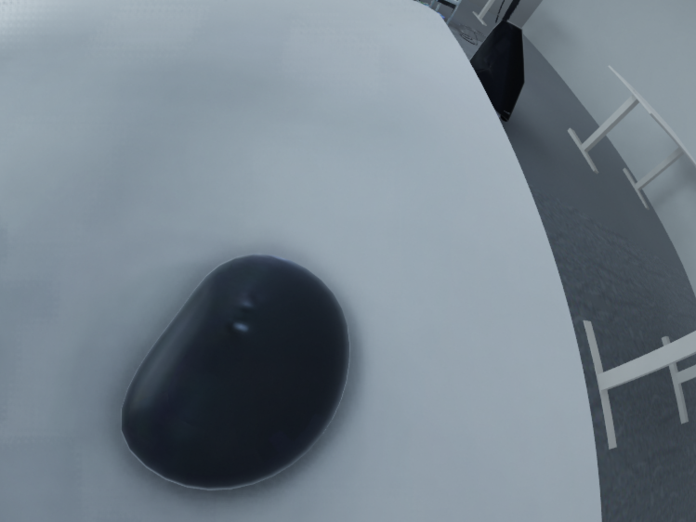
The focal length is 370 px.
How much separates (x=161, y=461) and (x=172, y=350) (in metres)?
0.035

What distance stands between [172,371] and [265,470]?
1.71 inches

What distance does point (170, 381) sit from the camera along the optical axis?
9.7cm

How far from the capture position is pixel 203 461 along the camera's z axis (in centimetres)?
9.2

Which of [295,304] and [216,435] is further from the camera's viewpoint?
[295,304]

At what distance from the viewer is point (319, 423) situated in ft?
0.384

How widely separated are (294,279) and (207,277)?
0.033 metres

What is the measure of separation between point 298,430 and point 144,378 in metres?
0.053

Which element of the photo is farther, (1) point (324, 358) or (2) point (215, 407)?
(1) point (324, 358)

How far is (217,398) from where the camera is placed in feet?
0.322

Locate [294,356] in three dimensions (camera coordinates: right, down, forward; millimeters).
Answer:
(-18, 31, 116)

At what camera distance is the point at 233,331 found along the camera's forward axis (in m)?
0.111

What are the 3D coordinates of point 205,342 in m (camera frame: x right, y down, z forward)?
(-0.045, 0.025, 0.107)

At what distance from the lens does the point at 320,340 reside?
0.416 ft

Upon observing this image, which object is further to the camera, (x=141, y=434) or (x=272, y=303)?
(x=272, y=303)

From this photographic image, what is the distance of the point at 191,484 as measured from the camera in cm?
9.3

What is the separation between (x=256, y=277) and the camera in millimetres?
130
